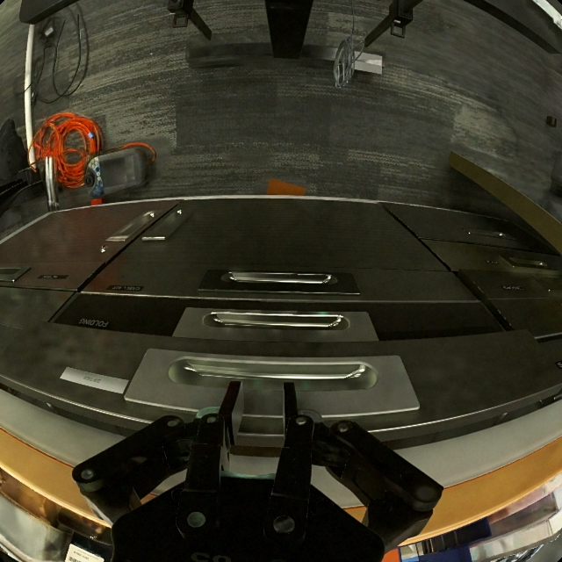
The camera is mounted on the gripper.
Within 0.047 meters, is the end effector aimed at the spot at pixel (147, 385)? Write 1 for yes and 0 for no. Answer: 0
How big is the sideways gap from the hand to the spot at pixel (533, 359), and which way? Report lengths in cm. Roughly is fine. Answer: It comes to 26 centimeters to the right.
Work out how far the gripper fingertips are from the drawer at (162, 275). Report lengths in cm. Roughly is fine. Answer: Around 27 centimeters, I'd say.
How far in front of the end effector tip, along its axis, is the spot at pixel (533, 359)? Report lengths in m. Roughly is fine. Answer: About 0.02 meters along the axis.
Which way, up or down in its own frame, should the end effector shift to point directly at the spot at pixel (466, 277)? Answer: Shift up.
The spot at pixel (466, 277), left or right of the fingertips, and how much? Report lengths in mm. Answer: Maybe 300 millimeters to the right.
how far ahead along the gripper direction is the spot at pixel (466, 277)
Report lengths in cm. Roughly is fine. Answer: 21 centimeters more.
